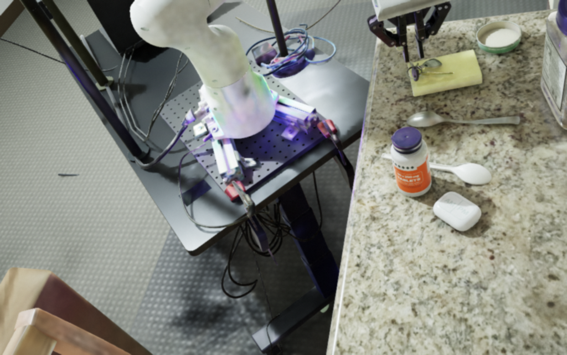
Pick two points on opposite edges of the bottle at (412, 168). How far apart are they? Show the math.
True size ~ 5.0 cm
Edges: (394, 172), (429, 166)
Size in the image = sqrt((429 - 394)**2 + (172 - 166)**2) = 36 px
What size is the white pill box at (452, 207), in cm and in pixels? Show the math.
True size ~ 5.9 cm
Edges: (439, 199), (475, 223)
Size in the image = sqrt((475 - 439)**2 + (223 - 199)**2) = 43 px
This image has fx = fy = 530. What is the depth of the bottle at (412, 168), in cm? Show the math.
Depth = focal length * true size / size in the image = 530 * 5.0 / 36 = 73.6 cm
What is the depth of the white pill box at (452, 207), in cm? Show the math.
Depth = focal length * true size / size in the image = 530 * 5.9 / 43 = 72.7 cm
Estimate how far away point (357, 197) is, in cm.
81.0
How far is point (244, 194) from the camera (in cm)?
112.3
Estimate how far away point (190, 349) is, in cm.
182.4
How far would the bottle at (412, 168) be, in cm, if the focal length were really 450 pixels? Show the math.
Depth = focal length * true size / size in the image = 450 * 5.0 / 36 = 62.5 cm
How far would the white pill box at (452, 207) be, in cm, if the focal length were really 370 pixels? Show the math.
Depth = focal length * true size / size in the image = 370 * 5.9 / 43 = 50.8 cm
